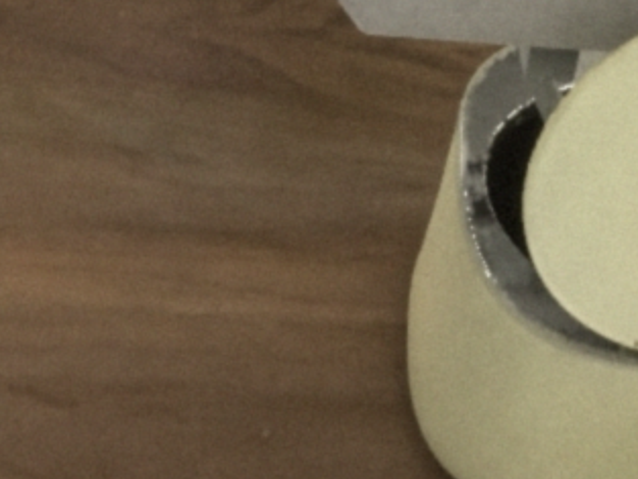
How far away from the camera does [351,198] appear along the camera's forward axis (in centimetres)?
50.2

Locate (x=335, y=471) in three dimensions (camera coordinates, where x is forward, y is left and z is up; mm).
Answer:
(438, -7, -96)

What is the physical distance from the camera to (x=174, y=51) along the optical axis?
545 millimetres

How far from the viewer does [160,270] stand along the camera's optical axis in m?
0.48

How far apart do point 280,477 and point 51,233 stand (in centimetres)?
15.7

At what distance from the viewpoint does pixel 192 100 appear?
1.739ft

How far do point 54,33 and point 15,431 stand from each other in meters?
0.21

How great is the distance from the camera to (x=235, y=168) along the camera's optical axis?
0.51 m

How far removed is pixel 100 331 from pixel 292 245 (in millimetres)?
93

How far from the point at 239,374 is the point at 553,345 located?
19.8cm

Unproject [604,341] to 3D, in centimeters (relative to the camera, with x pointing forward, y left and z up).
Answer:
(29.0, -8.0, -2.9)

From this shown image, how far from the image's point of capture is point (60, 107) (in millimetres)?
528

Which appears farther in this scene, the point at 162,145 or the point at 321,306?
the point at 162,145

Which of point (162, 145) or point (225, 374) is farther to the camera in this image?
point (162, 145)

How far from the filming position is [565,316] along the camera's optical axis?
11.61 inches

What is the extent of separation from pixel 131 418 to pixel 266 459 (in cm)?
6.0

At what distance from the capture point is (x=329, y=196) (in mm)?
503

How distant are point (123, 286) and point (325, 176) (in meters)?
0.11

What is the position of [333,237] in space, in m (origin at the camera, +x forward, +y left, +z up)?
(0.492, -0.007, 0.001)

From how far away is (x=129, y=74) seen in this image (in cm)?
53.8
